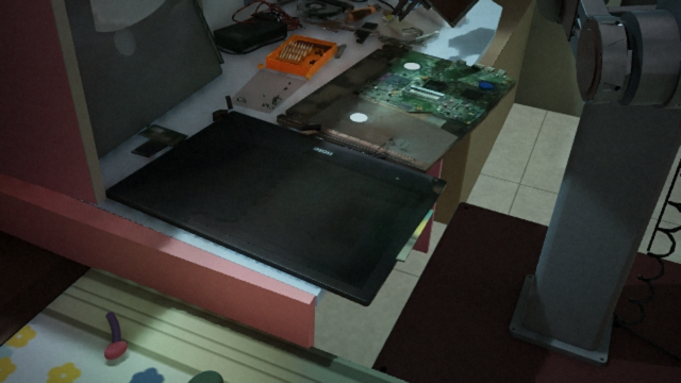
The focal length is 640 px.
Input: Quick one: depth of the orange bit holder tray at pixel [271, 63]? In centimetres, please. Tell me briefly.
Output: Looks like 113.0 cm.
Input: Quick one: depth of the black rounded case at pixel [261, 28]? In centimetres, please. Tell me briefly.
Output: Looks like 122.7 cm.
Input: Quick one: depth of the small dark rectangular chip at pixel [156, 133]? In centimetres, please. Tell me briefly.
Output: Looks like 93.5 cm.
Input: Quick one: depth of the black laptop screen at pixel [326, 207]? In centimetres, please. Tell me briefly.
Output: Looks like 79.6 cm.
